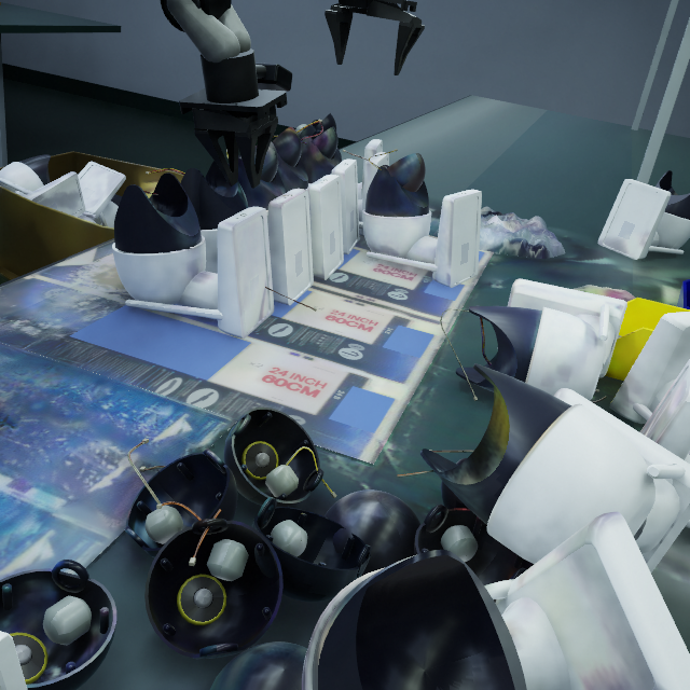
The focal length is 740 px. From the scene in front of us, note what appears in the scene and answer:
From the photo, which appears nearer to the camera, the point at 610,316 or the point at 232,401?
the point at 232,401

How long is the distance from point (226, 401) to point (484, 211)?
95.8cm

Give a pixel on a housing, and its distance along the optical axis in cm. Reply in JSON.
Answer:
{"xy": [166, 239], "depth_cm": 89.3}

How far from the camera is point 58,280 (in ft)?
3.203

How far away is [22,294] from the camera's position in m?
0.923

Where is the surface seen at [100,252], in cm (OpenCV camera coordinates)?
(-36.0, -13.6, 108.6)

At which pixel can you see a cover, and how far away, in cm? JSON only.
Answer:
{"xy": [222, 588], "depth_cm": 52.1}

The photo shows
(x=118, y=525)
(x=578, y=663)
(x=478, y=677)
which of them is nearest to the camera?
(x=478, y=677)

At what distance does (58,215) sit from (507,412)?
1295 mm

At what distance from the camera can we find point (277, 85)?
2.808 feet

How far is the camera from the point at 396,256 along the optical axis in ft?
4.028

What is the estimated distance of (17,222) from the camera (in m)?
1.628

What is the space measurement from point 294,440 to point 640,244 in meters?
1.063

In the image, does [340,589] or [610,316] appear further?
[610,316]

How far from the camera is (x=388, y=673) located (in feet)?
1.183

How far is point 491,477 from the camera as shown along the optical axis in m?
0.502

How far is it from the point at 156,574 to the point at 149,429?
0.749ft

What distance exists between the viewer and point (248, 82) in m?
0.776

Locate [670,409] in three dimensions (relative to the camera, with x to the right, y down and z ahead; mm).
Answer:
(302, 60, 684)
